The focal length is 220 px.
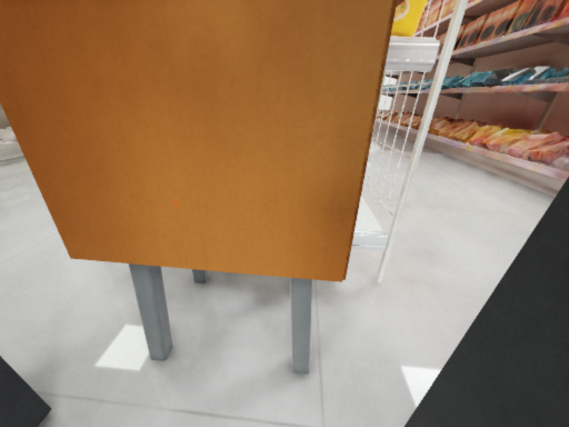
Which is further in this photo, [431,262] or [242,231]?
[431,262]

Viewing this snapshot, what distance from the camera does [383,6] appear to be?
135 millimetres

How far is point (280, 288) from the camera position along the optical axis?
540 millimetres

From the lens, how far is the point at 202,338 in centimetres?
42.1

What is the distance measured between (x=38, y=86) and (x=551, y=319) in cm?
38.8

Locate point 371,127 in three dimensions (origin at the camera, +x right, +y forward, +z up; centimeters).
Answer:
(6.6, 16.7, 6.5)

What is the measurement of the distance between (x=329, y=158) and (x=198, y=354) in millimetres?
415

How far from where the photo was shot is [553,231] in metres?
0.13

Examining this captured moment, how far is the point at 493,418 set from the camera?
0.524ft

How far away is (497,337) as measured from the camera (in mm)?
161

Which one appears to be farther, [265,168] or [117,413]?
[117,413]

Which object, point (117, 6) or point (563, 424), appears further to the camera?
point (117, 6)

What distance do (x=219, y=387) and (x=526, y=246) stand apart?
42.2 centimetres

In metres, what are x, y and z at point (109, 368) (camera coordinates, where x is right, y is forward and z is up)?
(-0.293, 0.369, -0.259)

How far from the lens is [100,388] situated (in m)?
0.34

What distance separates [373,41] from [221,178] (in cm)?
14.8

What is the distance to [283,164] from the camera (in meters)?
0.18
